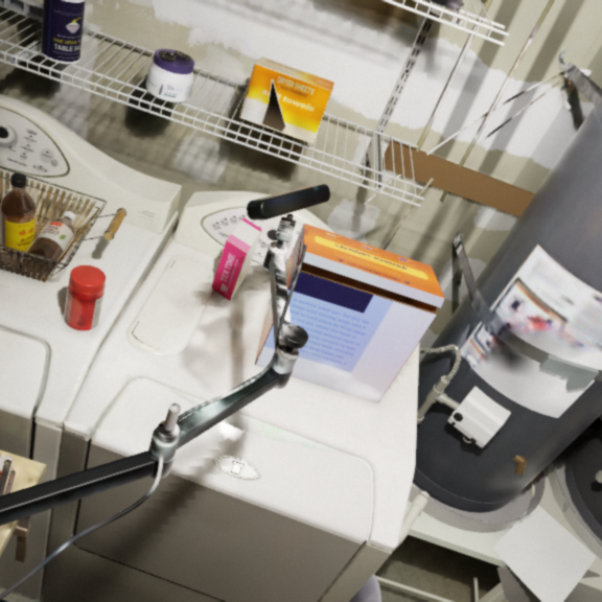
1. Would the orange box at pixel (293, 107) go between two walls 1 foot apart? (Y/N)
Y
